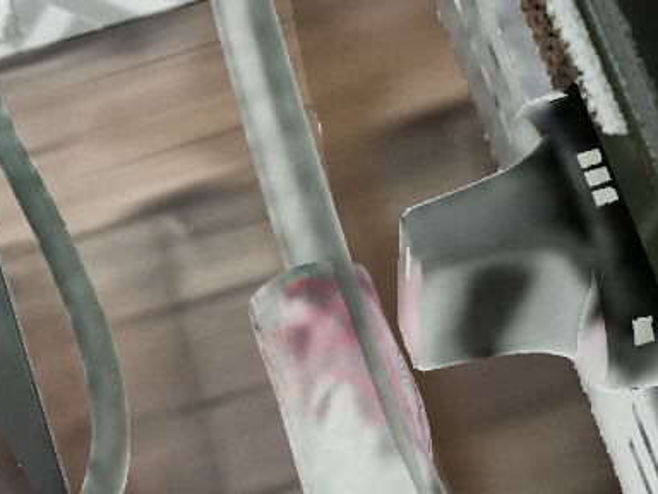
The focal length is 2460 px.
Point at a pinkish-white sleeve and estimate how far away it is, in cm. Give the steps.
Pixel: (336, 391)
Endpoints: (279, 408), (369, 375)
Apparent size = √((369 − 279)² + (408 − 375)²) = 96 px
Actual size ≈ 1.9 cm
Distance = focal length × actual size / apparent size = 2460 × 1.9 / 96 = 48.7 cm
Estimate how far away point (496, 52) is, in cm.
49.2
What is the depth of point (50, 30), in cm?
139.2
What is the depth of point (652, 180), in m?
0.334
